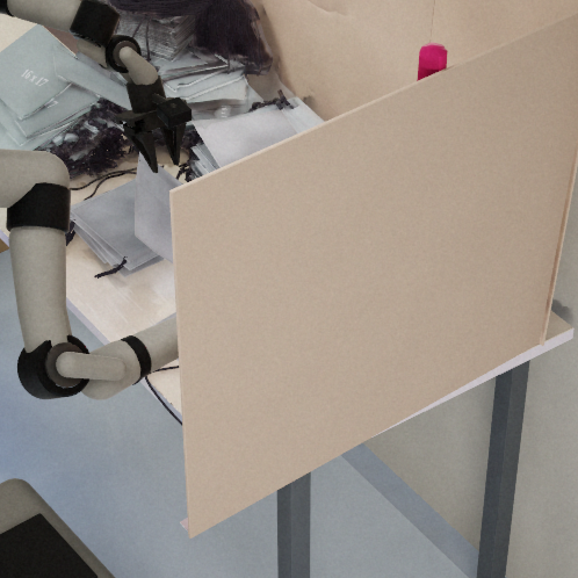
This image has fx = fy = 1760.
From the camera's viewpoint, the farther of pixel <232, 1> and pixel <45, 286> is pixel <232, 1>.
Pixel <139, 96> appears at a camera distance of two hundred seventy-five centimetres.
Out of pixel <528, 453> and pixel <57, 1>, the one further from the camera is pixel <528, 453>.
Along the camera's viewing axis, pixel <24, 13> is two hundred seventy-five centimetres out.
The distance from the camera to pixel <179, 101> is two hundred seventy-one centimetres.
